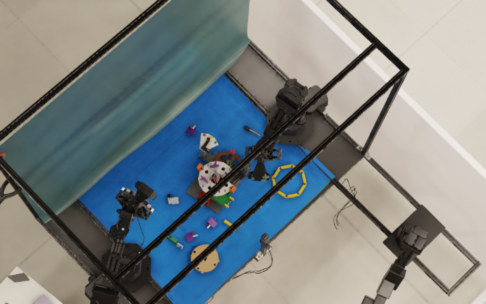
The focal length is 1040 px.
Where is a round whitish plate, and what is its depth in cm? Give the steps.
Position in the image: (215, 168)
Endpoints: (199, 183), (222, 162)
Apparent size = √((222 − 199)² + (183 − 162)²) = 31 px
Real size ≈ 13.3 cm
Depth = focal length × real size ÷ apparent size = 1040 × 13.3 ÷ 31 = 446.2 cm
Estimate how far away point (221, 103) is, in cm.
452.4
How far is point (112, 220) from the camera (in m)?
4.363
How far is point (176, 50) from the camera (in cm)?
400.7
